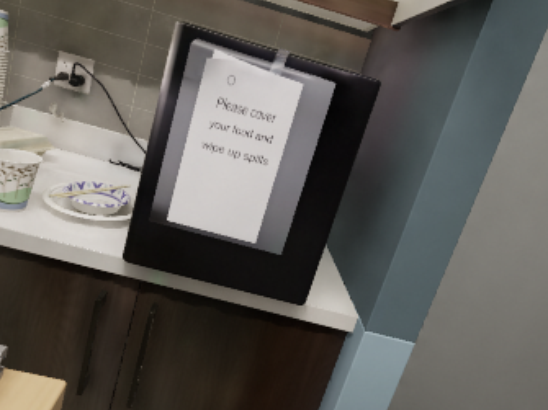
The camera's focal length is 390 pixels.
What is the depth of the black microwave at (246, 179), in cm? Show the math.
Actual size ≈ 43.7 cm
Endpoints: (220, 285), (278, 50)
Size in the image = √((278 − 220)² + (285 − 50)²) = 242 px
Distance = focal length × actual size / size in the image = 390 × 43.7 / 242 = 70.4 cm
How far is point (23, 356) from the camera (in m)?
0.804
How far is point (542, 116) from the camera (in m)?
1.317
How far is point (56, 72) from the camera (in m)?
1.252
